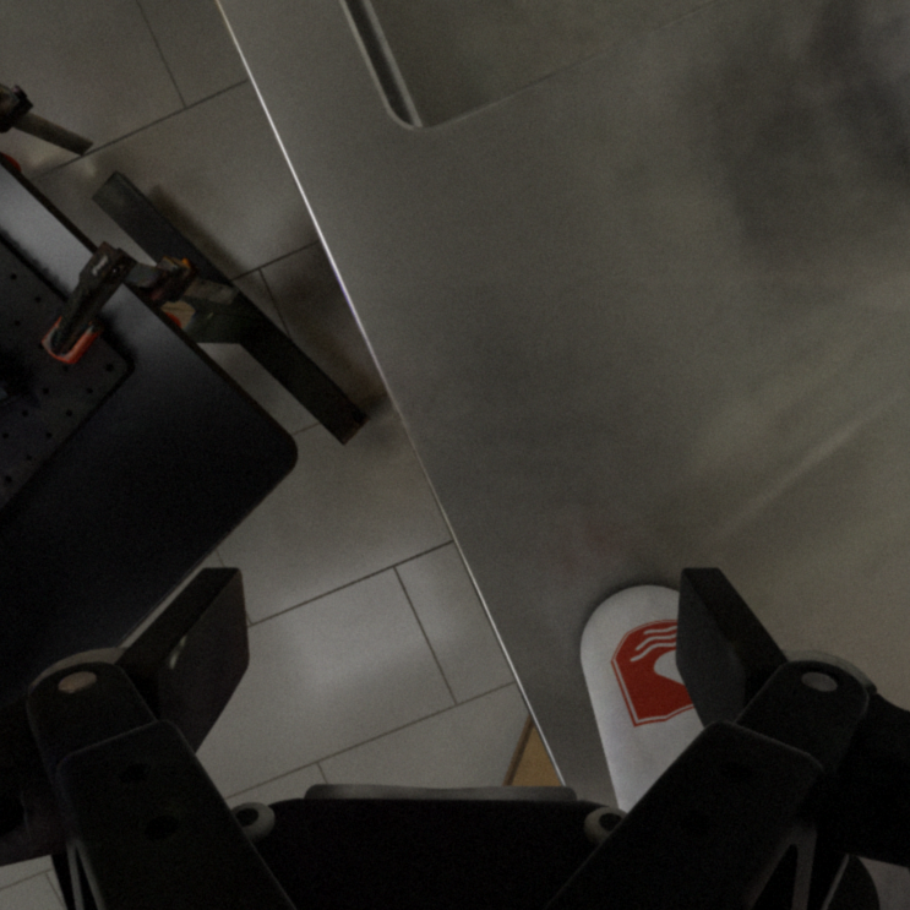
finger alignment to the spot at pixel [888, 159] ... Right 26 cm, then up 13 cm.
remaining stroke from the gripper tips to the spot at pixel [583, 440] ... 32 cm.
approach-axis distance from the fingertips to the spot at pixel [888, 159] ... 34 cm.
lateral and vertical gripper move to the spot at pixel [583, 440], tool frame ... Right 7 cm, then down 4 cm.
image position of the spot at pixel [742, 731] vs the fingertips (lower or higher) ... Lower.
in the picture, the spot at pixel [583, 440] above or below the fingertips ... Above.
